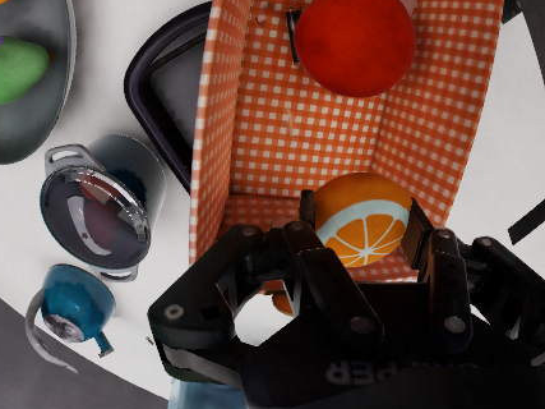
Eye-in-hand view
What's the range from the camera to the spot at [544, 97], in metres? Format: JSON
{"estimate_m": 0.271}
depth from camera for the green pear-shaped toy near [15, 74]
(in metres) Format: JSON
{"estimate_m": 0.203}
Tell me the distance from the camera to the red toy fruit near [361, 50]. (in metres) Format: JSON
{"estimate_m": 0.155}
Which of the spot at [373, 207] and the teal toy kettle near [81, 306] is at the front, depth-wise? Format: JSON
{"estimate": "spot at [373, 207]"}
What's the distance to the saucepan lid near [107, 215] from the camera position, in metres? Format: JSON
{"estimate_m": 0.239}
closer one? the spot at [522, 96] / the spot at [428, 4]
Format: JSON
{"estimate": "spot at [428, 4]"}
